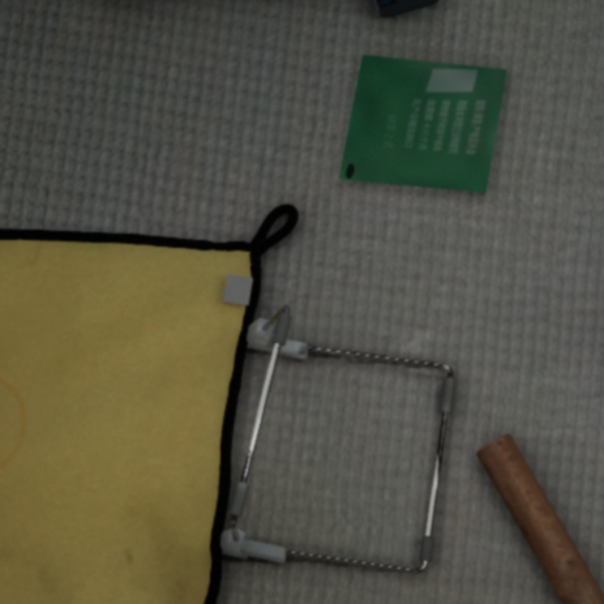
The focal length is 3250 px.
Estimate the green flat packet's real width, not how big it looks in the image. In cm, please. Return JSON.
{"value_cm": 10}
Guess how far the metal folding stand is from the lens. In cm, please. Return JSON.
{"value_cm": 202}
